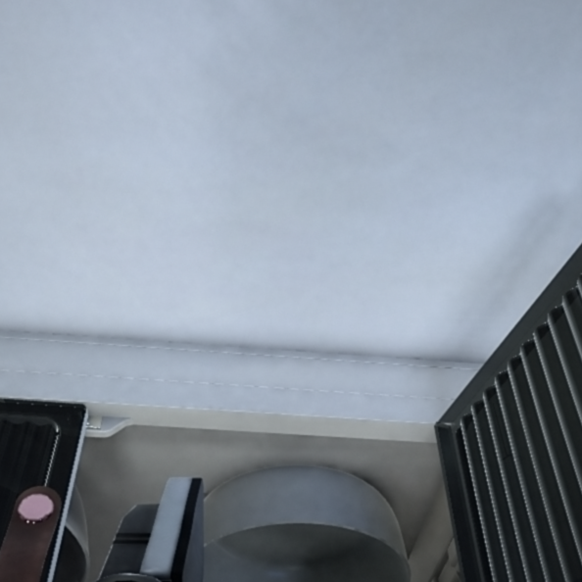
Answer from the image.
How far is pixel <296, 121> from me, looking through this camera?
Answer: 350 millimetres
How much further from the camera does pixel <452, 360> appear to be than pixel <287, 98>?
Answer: 115 millimetres
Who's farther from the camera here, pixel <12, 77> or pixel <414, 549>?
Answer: pixel <414, 549>
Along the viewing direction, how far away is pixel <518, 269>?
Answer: 411 millimetres
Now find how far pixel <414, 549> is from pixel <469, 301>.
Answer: 239 millimetres
